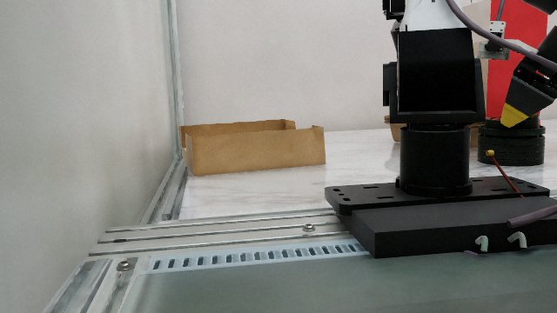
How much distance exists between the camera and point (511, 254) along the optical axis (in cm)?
33.8

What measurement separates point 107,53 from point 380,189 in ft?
1.050

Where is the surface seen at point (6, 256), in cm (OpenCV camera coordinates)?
(-14.0, 5.2, 23.6)

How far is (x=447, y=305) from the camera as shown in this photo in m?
0.266

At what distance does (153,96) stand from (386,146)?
1.490ft

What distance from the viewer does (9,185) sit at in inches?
9.61

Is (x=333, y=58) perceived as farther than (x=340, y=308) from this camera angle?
Yes

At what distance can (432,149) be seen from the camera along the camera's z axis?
0.405 m

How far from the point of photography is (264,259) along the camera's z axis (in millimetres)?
351

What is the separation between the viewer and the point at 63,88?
1.120ft

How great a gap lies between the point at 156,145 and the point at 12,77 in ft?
1.952

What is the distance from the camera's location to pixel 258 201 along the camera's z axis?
1.702 feet

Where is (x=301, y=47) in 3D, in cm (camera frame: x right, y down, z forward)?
(5.9, -28.2, 118.8)

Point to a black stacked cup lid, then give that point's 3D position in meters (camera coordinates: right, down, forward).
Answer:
(503, 161), at (0.322, 0.007, 0.659)

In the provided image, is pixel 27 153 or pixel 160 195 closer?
pixel 27 153

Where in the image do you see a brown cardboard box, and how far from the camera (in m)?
[245, 144], 0.682 m

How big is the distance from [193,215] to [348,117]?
0.825 m

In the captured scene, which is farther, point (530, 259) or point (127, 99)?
point (127, 99)

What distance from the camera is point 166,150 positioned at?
3.331ft
